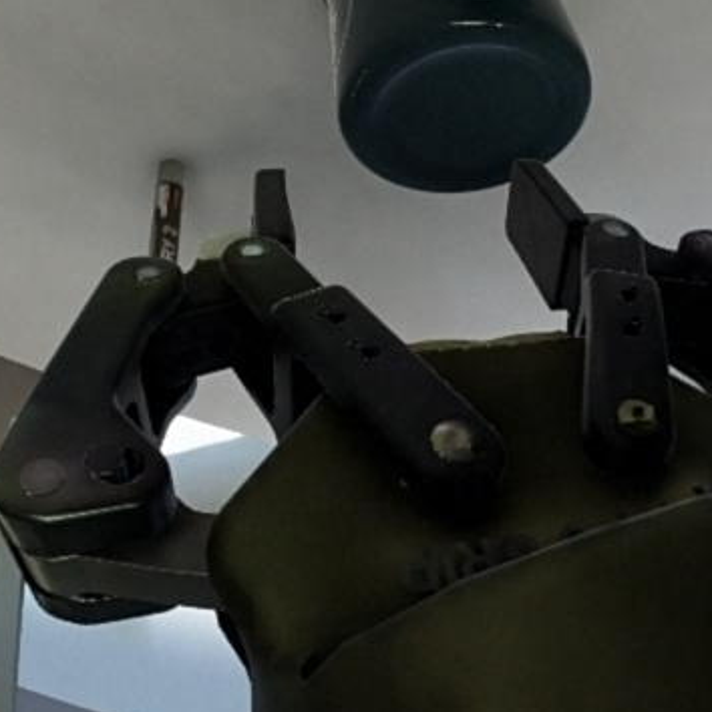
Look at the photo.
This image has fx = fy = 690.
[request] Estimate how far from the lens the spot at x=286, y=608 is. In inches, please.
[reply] 2.7 inches
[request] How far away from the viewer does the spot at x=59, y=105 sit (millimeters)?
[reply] 331 millimeters
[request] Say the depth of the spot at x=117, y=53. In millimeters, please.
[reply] 301 millimeters
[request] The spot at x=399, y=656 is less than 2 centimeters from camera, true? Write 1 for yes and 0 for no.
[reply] 0
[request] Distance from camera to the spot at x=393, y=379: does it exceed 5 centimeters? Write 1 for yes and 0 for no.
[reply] 1
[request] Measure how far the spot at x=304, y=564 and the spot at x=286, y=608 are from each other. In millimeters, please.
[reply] 6 millimeters
